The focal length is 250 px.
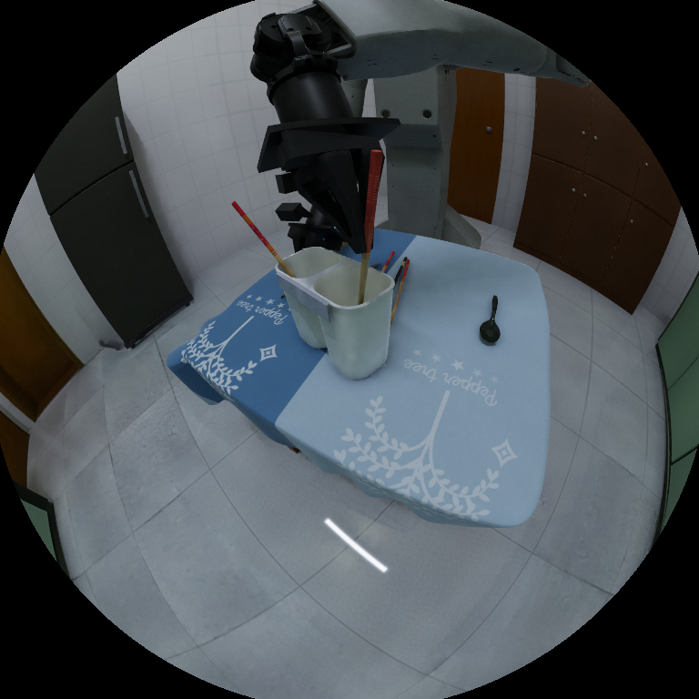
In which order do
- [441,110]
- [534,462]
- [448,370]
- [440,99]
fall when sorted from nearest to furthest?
1. [534,462]
2. [448,370]
3. [440,99]
4. [441,110]

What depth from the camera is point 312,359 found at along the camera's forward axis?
0.341m

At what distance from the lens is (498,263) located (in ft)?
1.618

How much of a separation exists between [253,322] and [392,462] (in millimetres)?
318

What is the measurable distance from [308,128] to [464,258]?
1.641ft

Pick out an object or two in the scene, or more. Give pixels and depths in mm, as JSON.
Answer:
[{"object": "red ended chopstick", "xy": [375, 161], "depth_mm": 118}, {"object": "white double utensil holder", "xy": [330, 316], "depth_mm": 244}]

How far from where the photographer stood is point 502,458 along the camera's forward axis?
0.727 feet

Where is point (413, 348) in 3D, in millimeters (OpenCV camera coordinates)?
(90, -2, 341)

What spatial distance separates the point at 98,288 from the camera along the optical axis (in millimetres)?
862

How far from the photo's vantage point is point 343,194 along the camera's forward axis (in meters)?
0.141

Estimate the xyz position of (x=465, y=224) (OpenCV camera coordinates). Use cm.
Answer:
(51.4, -55.5, 92.7)

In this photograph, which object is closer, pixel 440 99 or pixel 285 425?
pixel 285 425

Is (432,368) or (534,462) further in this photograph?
(432,368)

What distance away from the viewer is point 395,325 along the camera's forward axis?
37.4cm

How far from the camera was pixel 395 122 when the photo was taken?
131 mm

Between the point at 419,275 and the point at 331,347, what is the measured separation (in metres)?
0.277

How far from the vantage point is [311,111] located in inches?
4.49

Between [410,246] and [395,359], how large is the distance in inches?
14.22
